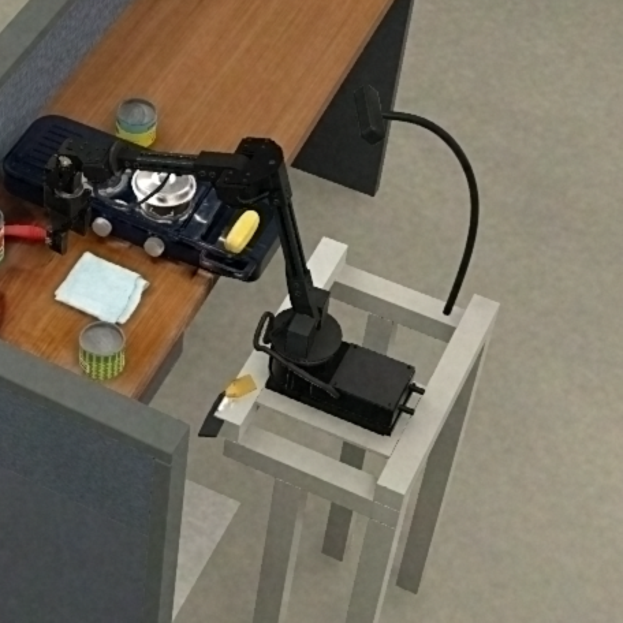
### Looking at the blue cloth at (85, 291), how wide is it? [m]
0.11 metres

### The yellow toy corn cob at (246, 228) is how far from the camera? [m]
2.67 metres

